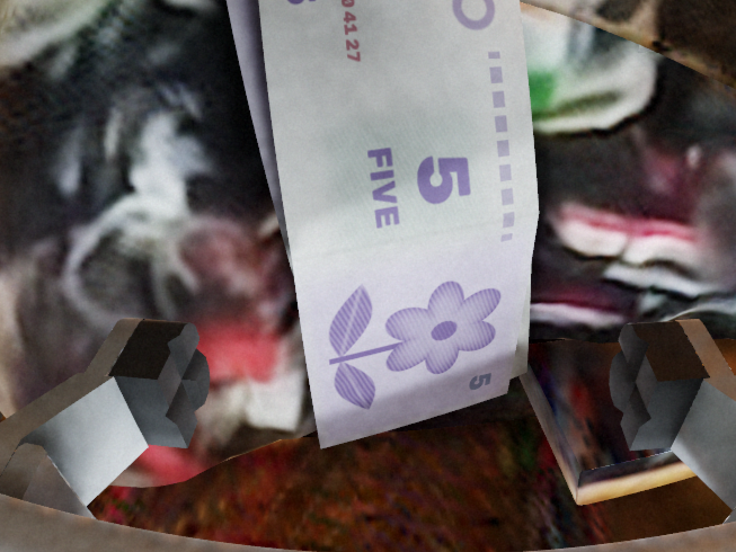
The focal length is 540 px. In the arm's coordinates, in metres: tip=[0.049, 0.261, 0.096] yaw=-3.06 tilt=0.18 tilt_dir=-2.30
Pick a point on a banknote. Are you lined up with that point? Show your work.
Banknote: at (445, 82)
Spot straight below the gripper: (392, 268)
Error right in the picture ≈ 0.013 m
Error up in the picture ≈ 0.042 m
Picture right, in the arm's axes = (cos(yaw), sin(yaw)) = (cos(-3.06), sin(-3.06)) = (-0.997, -0.082)
Picture up, in the arm's axes = (-sin(yaw), cos(yaw)) = (0.082, -0.997)
Move = error right × picture right + error up × picture up = 0.013 × (-0.997, -0.082) + 0.042 × (0.082, -0.997) = (-0.010, -0.043) m
New position = tip + move = (0.049, 0.261) + (-0.010, -0.043) = (0.039, 0.218) m
Distance to move = √((-0.010)² + (-0.043)²) = 0.044 m
Lined up (within 0.02 m)? 0.044 ≥ 0.02, so no
